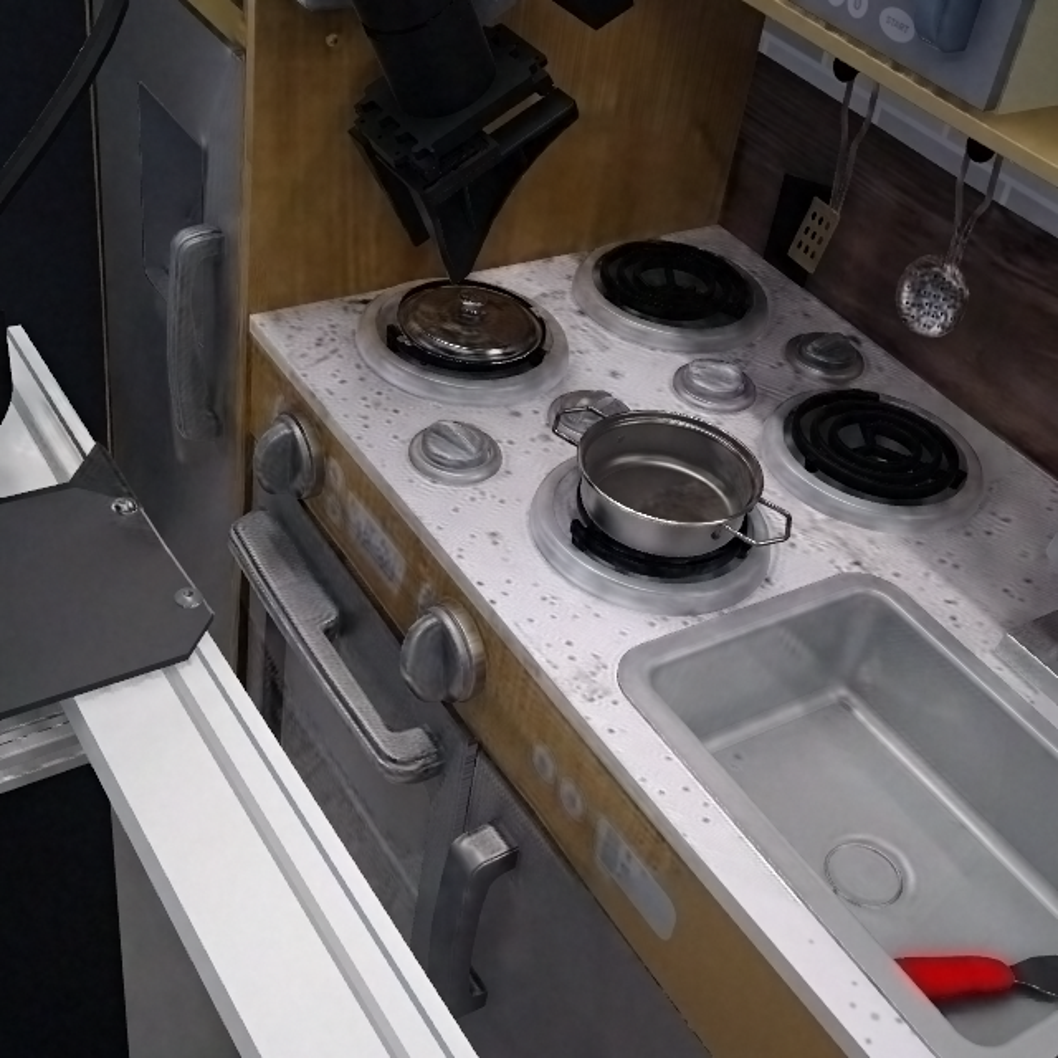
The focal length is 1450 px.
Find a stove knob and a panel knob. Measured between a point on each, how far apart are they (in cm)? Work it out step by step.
Stove knob: pixel (824, 356), depth ~ 94.8 cm
Panel knob: pixel (273, 457), depth ~ 88.0 cm
Difference in the image plane ~ 35.5 cm
Depth difference = 94.8 - 88.0 = 6.8 cm
Total distance = sqrt(difference in the image plane**2 + depth difference**2) = sqrt(35.5**2 + 6.8**2) = 36.1 cm
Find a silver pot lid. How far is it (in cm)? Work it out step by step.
Pixel: (498, 323)
Edge pixels: (398, 325), (541, 325)
Apparent size = 541 - 398 = 143 px
True size ~ 9.1 cm
Distance = focal length * true size / apparent size = 1450 * 9.1 / 143 = 92.3 cm
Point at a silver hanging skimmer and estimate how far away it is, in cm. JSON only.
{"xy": [954, 271], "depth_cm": 85.1}
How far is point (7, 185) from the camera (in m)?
0.23
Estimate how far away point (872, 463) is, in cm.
84.7
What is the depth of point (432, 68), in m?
0.74
